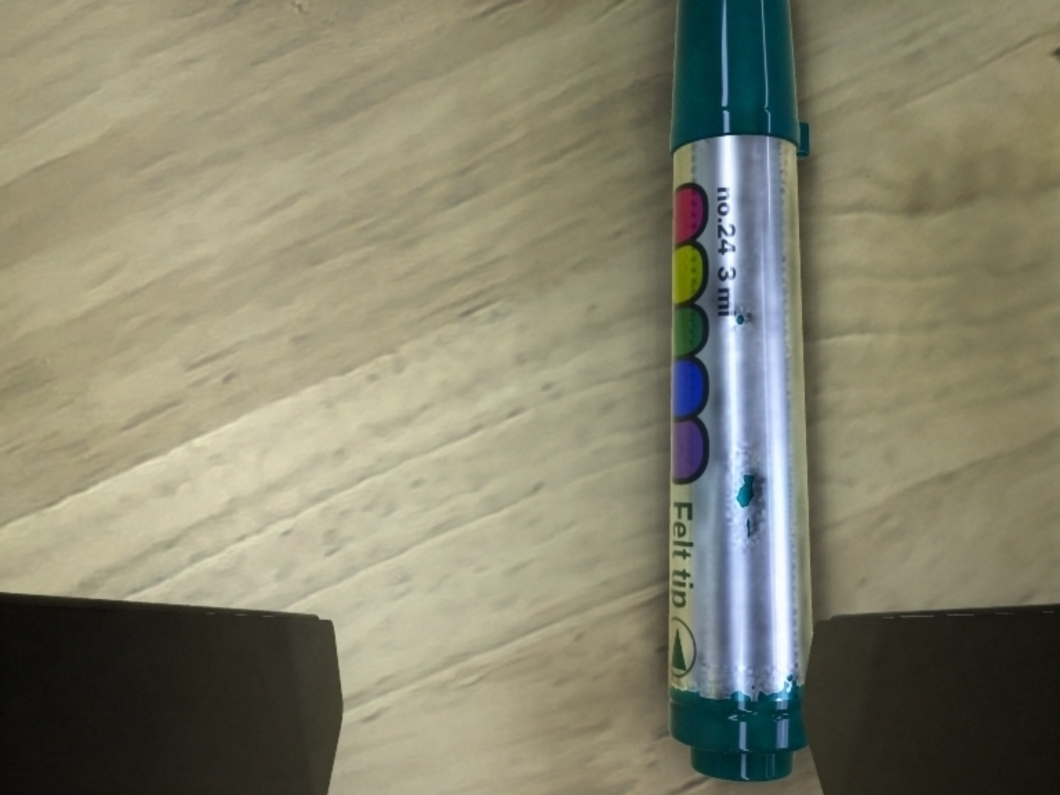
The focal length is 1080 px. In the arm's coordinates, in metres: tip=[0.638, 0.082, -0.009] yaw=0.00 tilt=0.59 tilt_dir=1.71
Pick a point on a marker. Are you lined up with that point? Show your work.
Marker: at (732, 184)
Going straight down, the gripper lands at: (595, 584)
Gap right in the picture ≈ 0.019 m
Gap up in the picture ≈ 0.055 m
Picture right, in the arm's axes = (cos(yaw), sin(yaw)) = (cos(0.00), sin(0.00)) = (1.000, 0.000)
Picture up, in the arm's axes = (-sin(yaw), cos(yaw)) = (0.000, 1.000)
Move = gap right · picture right + gap up · picture up = 0.019 · (1.000, 0.000) + 0.055 · (0.000, 1.000) = (0.019, 0.055) m
Goal = tip + move = (0.638, 0.082) + (0.019, 0.055) = (0.657, 0.137) m
Distance to move = √(0.019² + 0.055²) = 0.058 m
Lined up (within 0.02 m)? 0.058 ≥ 0.02, so no
